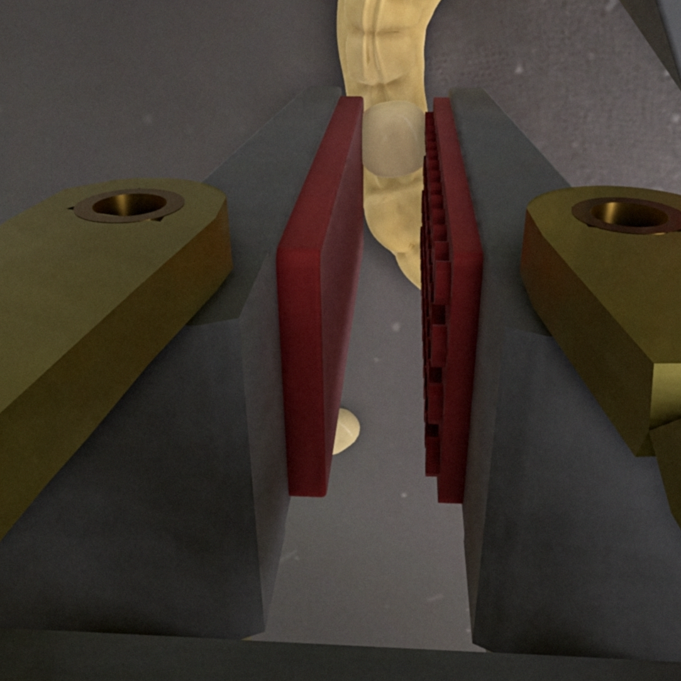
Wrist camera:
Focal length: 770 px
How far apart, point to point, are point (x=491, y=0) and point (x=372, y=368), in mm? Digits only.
64
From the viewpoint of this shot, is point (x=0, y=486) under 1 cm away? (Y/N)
N.
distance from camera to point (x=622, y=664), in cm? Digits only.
2.2
